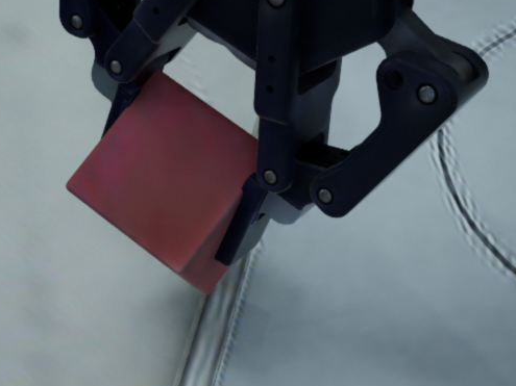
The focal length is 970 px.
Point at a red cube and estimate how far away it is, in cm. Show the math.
Position in the image: (179, 150)
Opposite edges: (134, 242), (229, 119)
Apparent size = √((229 − 134)² + (242 − 119)²) = 155 px
Real size ≈ 5.0 cm
Depth = focal length × real size ÷ apparent size = 970 × 5.0 ÷ 155 = 31.3 cm
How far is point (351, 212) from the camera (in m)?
0.403
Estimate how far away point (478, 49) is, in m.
0.478
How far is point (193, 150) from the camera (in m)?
0.311
